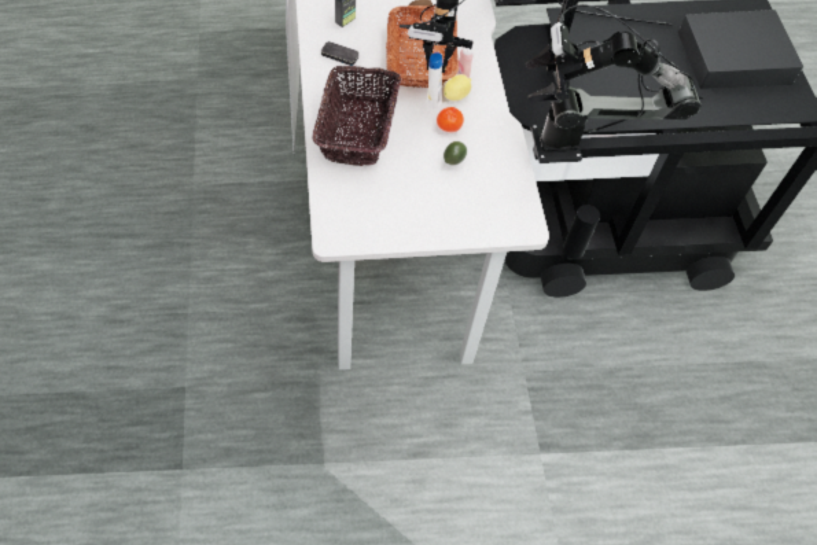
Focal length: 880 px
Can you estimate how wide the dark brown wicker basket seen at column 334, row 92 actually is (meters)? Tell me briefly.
0.20 m, roughly.
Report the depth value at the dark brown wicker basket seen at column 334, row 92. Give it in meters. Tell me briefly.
Depth: 2.46 m.
